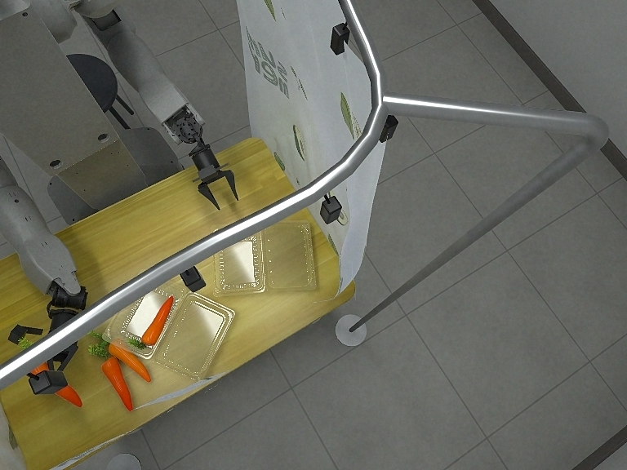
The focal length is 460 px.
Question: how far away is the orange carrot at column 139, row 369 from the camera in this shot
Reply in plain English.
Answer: About 119 cm from the camera.

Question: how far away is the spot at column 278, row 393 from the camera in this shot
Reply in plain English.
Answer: About 192 cm from the camera.

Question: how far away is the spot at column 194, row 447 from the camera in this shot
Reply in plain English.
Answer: About 184 cm from the camera.

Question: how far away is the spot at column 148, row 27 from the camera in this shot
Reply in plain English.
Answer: About 245 cm from the camera.

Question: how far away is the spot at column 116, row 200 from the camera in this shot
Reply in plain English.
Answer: About 143 cm from the camera.

